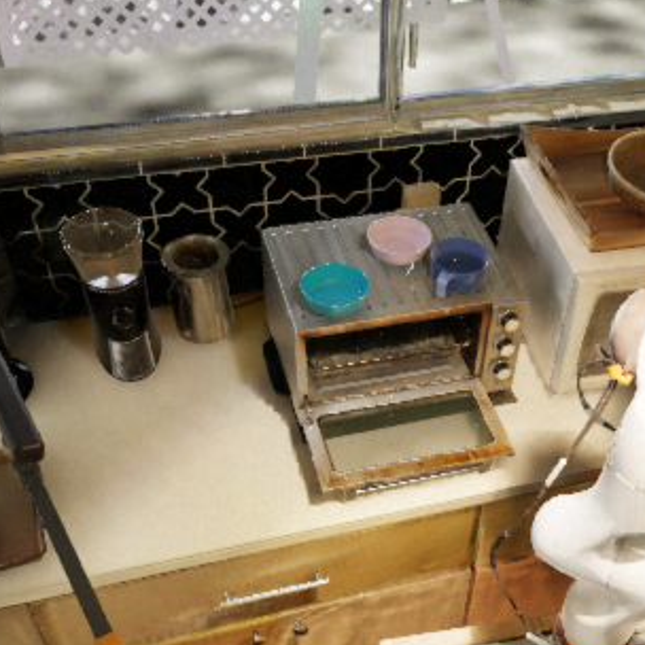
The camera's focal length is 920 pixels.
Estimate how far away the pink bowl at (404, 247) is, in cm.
167.4
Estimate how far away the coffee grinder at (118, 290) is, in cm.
169.4
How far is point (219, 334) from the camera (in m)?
1.86
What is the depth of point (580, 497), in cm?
126.2
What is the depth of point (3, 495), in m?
1.58
